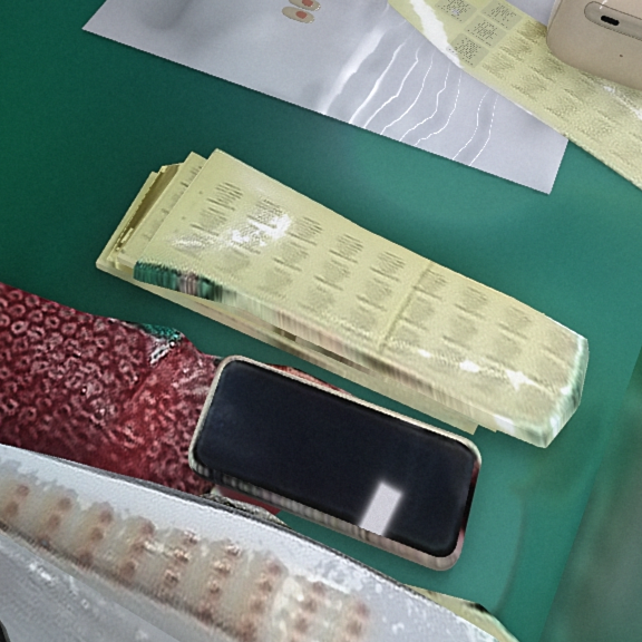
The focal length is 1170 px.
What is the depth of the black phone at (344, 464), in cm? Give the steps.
Real size ≈ 16.6 cm
Edges: (201, 412), (470, 511)
Size in pixels = √((470 − 201)² + (511 − 412)²) = 287 px
Depth = focal length × real size ÷ size in pixels = 1170 × 16.6 ÷ 287 = 67.7 cm
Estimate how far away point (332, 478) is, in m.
0.677
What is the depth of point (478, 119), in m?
0.825
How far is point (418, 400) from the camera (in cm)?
71.7
